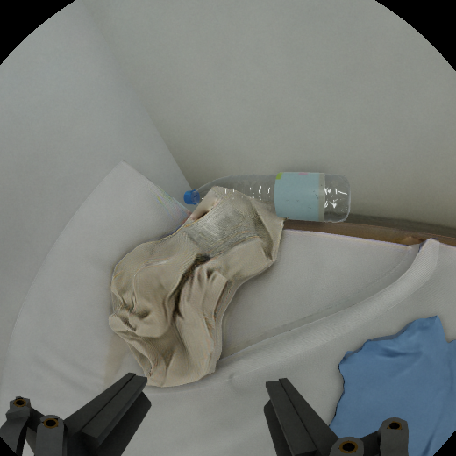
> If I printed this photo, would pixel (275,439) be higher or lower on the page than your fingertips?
Pixel (275,439) is lower in the photo.
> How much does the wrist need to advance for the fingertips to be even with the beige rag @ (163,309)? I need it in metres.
Approx. 0.105 meters.
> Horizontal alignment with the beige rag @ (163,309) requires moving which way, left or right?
The answer is left.
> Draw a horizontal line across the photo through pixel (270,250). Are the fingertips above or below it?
In the photo, the fingertips are below pixel (270,250).
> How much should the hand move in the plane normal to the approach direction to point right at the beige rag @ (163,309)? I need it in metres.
It's 0.056 meters to the left and 0.031 meters up in the gripper's frame.
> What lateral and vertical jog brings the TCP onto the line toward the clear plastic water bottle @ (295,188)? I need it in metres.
0.116 meters to the right and 0.196 meters up.
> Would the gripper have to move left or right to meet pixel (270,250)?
Right, that's it.
